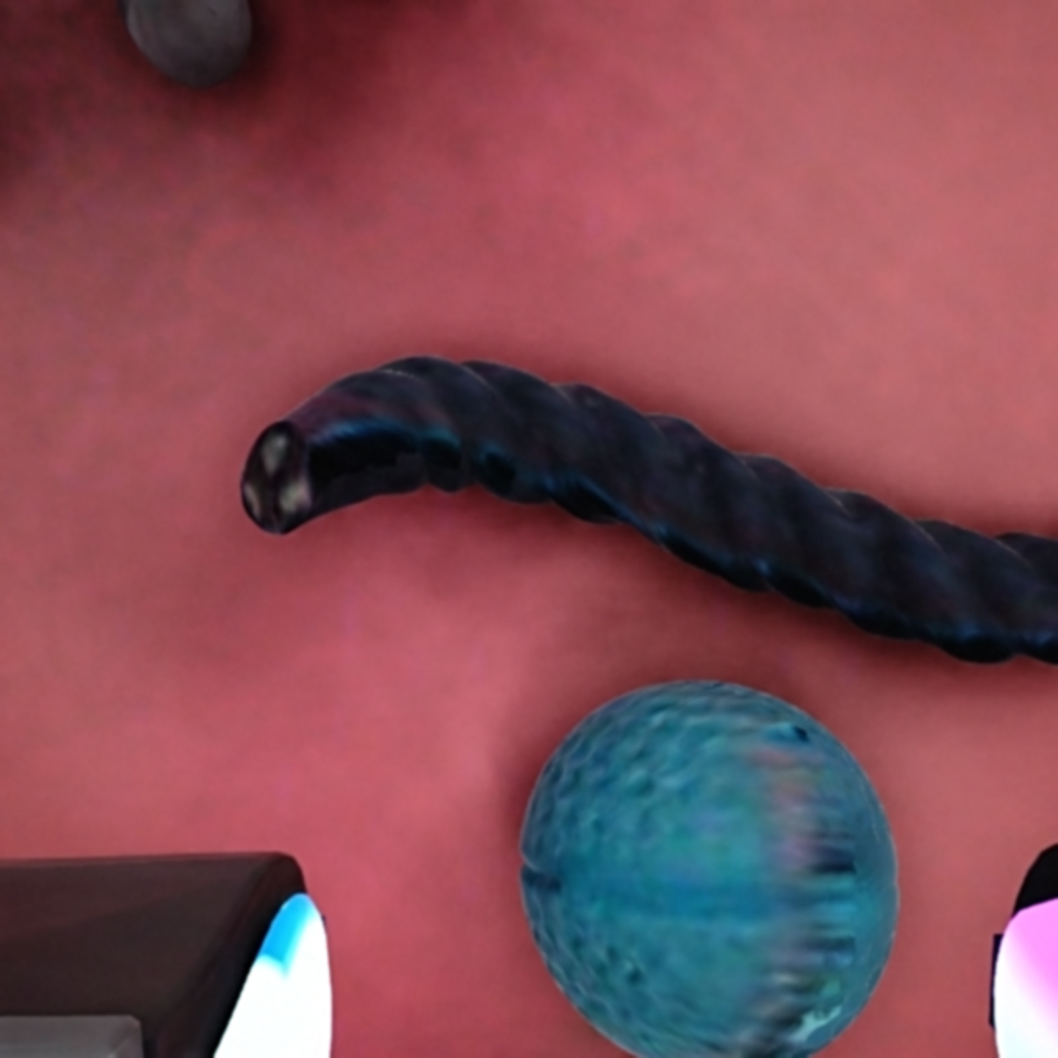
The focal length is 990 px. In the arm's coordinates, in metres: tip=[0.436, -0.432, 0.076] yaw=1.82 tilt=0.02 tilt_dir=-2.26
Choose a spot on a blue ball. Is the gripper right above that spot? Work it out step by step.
Blue ball: pixel (653, 860)
Where the gripper would land: (627, 835)
Error right in the picture ≈ 0.003 m
Error up in the picture ≈ -0.002 m
Picture right, in the arm's axes = (cos(yaw), sin(yaw)) = (cos(1.82), sin(1.82)) = (-0.247, 0.969)
Picture up, in the arm's axes = (-sin(yaw), cos(yaw)) = (-0.969, -0.247)
Move = error right × picture right + error up × picture up = 0.003 × (-0.247, 0.969) + (-0.002) × (-0.969, -0.247) = (0.001, 0.003) m
New position = tip + move = (0.436, -0.432) + (0.001, 0.003) = (0.437, -0.429) m
Length of the move = √(0.001² + 0.003²) = 0.003 m
Lined up (within 0.02 m)? 0.003 < 0.02, so yes
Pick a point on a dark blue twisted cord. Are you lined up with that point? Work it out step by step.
Dark blue twisted cord: pixel (710, 506)
Where the gripper would land: (627, 835)
Error right in the picture ≈ 0.011 m
Error up in the picture ≈ 0.031 m
Picture right, in the arm's axes = (cos(yaw), sin(yaw)) = (cos(1.82), sin(1.82)) = (-0.247, 0.969)
Picture up, in the arm's axes = (-sin(yaw), cos(yaw)) = (-0.969, -0.247)
Move = error right × picture right + error up × picture up = 0.011 × (-0.247, 0.969) + 0.031 × (-0.969, -0.247) = (-0.033, 0.003) m
New position = tip + move = (0.436, -0.432) + (-0.033, 0.003) = (0.403, -0.429) m
Length of the move = √((-0.033)² + 0.003²) = 0.033 m
Lined up (within 0.02 m)? 0.033 ≥ 0.02, so no
